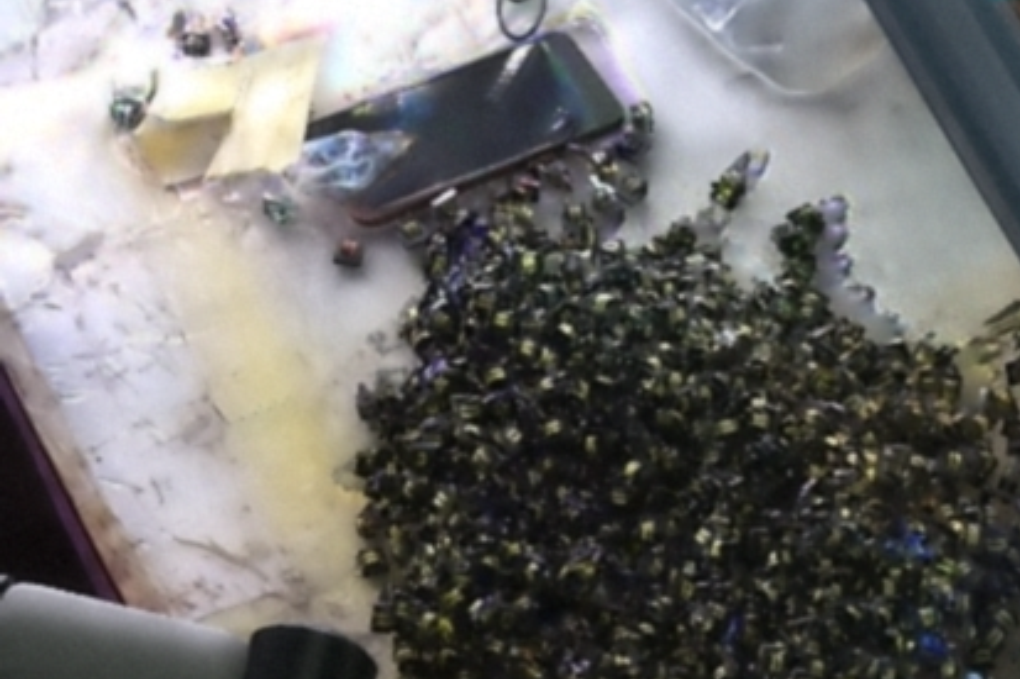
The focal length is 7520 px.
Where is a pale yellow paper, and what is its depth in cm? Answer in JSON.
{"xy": [233, 139], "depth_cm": 406.0}
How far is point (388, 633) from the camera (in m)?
3.879
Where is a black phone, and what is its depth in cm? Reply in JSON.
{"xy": [492, 132], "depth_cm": 408.0}
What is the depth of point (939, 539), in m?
3.873
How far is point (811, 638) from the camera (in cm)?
382.6
